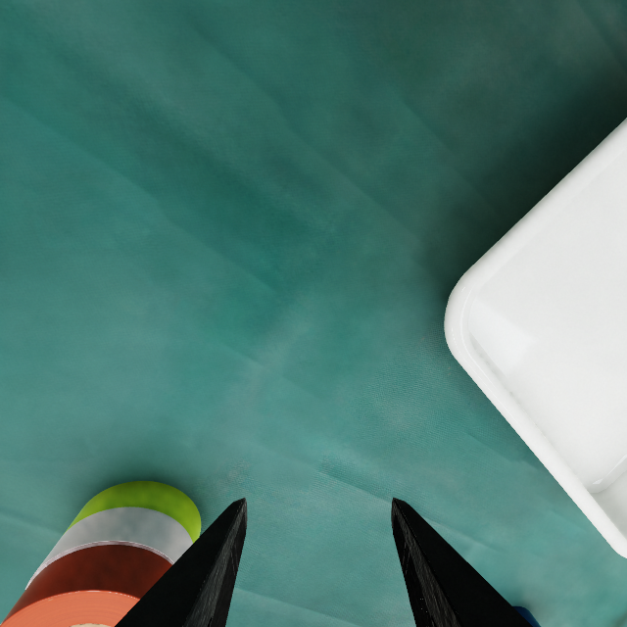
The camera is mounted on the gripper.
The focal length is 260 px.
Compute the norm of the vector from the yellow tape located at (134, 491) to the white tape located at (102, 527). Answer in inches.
The yellow tape located at (134, 491) and the white tape located at (102, 527) sit about 0.9 inches from each other.
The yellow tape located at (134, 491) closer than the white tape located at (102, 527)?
nope
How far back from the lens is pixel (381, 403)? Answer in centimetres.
Looking through the camera, pixel (381, 403) is about 18.7 centimetres away.
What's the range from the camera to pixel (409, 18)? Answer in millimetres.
Looking through the camera, pixel (409, 18) is about 141 millimetres away.
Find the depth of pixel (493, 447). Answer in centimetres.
From the lens, pixel (493, 447) is about 21.3 centimetres away.
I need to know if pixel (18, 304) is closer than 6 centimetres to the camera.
nope
